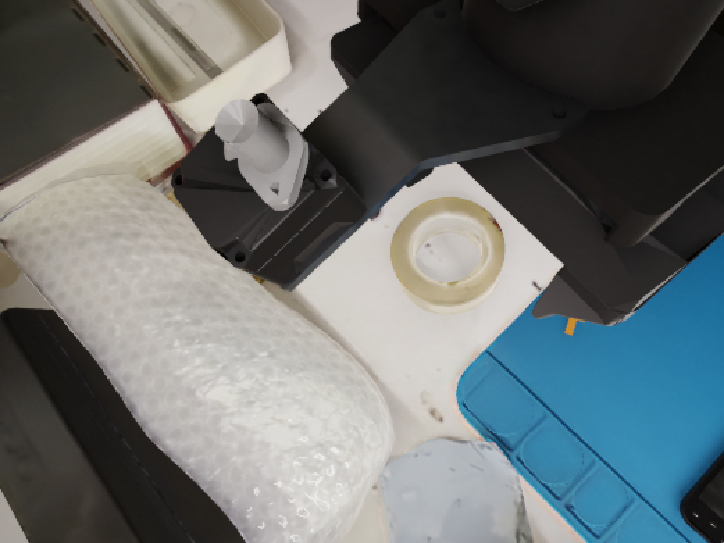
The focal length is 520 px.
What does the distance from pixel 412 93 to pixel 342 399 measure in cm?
16.1

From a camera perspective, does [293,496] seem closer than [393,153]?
No

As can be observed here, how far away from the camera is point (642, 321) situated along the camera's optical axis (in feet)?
0.898

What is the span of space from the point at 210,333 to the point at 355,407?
0.260 feet

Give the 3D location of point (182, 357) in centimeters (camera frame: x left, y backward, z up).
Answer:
(8.5, -25.2, -4.1)

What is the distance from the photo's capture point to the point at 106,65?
0.329m

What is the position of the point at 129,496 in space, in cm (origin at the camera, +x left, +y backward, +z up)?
(10.8, -24.4, -10.5)

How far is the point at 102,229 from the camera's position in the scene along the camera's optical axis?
0.286 meters

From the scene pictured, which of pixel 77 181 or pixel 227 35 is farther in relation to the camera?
pixel 227 35

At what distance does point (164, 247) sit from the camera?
0.287 meters

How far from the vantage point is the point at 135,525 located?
0.233 m

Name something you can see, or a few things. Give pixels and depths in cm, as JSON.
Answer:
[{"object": "grey flat bar", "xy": [191, 46], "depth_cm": 37.7}, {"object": "clear tape roll", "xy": [449, 217], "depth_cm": 29.1}, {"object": "pale blue sheet", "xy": [439, 486], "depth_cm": 26.5}, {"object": "bubble wrap roll", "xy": [93, 257], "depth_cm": 27.9}]

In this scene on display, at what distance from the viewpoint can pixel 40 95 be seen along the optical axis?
1.062 ft

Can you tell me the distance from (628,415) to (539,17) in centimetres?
22.3

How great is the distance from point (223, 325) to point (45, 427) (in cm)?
9.5

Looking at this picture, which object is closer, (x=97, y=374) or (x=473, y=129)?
(x=473, y=129)

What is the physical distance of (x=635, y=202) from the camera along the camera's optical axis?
10.8 centimetres

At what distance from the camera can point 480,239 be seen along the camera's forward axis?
0.937ft
